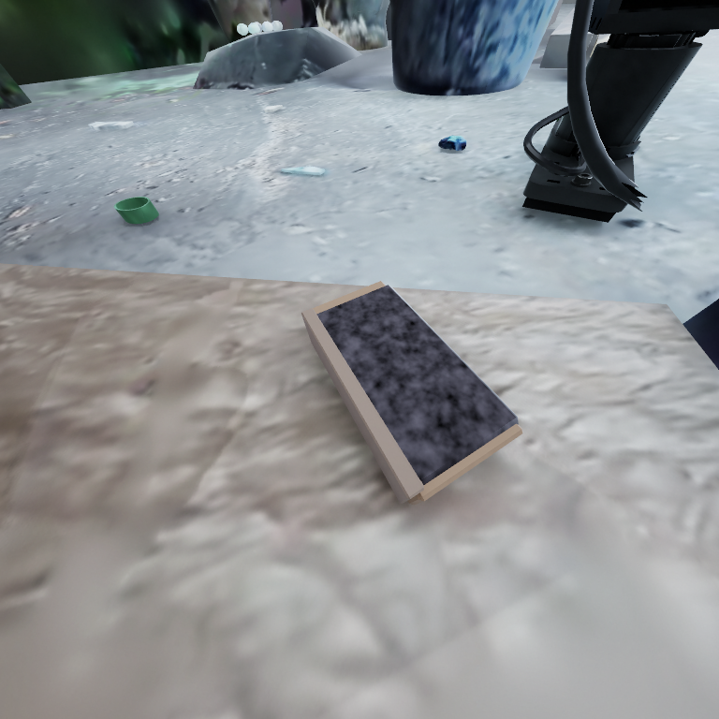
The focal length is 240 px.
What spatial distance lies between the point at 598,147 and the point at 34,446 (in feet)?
1.066

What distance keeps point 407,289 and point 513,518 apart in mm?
104

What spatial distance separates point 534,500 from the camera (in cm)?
7.3

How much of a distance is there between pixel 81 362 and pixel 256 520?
0.115 m

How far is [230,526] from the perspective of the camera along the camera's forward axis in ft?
0.240

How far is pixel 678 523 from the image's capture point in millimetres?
69

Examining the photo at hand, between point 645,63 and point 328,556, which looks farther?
point 645,63

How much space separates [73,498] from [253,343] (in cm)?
7.8

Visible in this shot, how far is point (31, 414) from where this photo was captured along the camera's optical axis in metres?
0.098

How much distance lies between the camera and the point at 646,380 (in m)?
0.094

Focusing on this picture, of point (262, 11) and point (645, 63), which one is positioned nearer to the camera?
point (645, 63)

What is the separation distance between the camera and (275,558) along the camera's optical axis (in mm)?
68

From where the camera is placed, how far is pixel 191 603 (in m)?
0.064

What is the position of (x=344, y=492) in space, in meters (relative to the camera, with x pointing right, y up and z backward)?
(-0.005, -0.043, -0.077)

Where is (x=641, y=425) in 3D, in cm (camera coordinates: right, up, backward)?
(9.9, -2.3, -8.4)

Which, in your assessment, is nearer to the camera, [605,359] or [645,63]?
[605,359]

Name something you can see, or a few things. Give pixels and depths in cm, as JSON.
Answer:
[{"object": "green bottle cap", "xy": [133, 206], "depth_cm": 23.5}, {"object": "sanding block", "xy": [411, 428], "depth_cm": 6.5}]

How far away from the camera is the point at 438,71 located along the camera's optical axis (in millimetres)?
433
